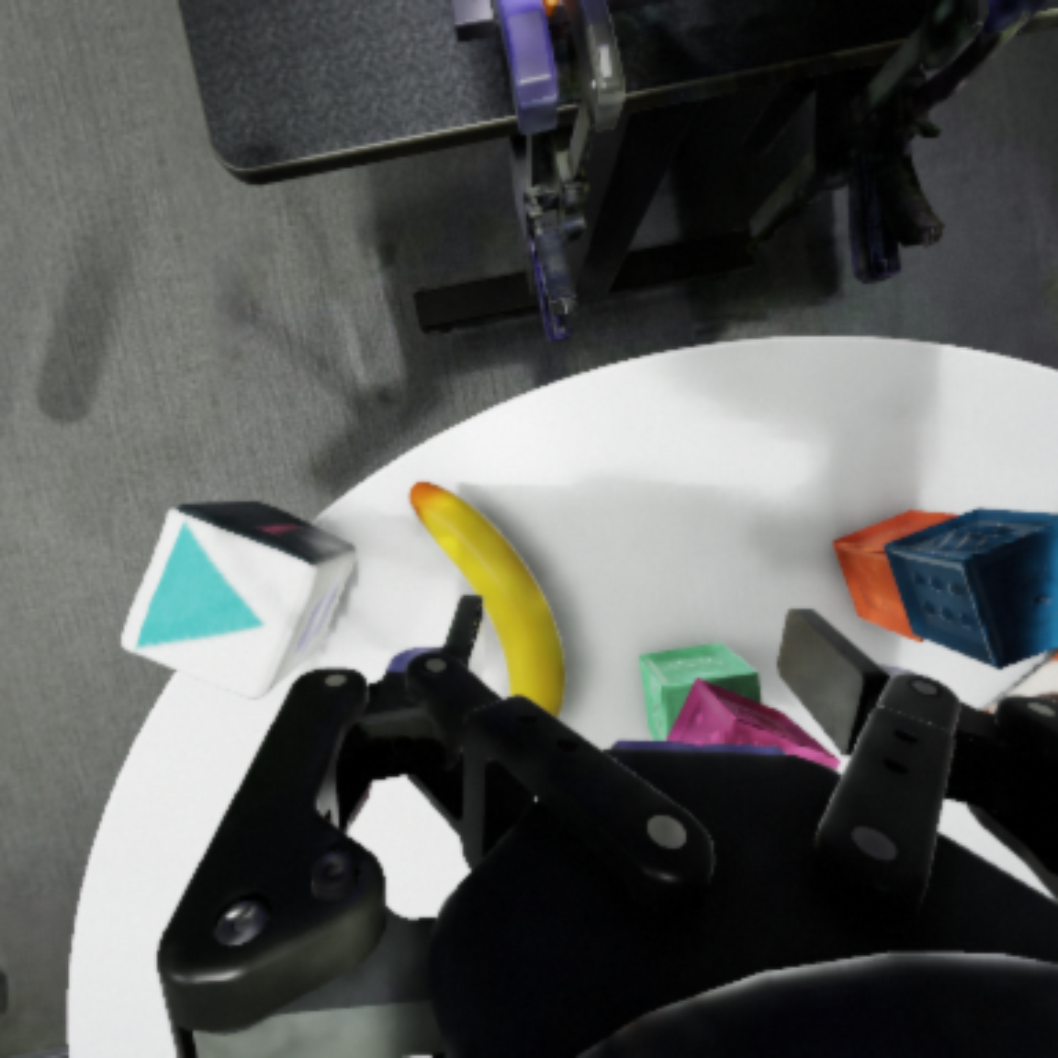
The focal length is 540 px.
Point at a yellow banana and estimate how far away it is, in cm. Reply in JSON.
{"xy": [478, 557], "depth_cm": 30.9}
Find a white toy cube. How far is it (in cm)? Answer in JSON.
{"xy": [210, 590], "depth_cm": 26.3}
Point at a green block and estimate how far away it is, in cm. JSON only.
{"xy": [714, 662], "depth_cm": 32.5}
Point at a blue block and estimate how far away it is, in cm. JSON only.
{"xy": [962, 579], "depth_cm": 24.5}
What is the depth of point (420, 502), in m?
0.312
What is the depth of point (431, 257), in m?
1.035
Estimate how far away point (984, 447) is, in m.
0.338
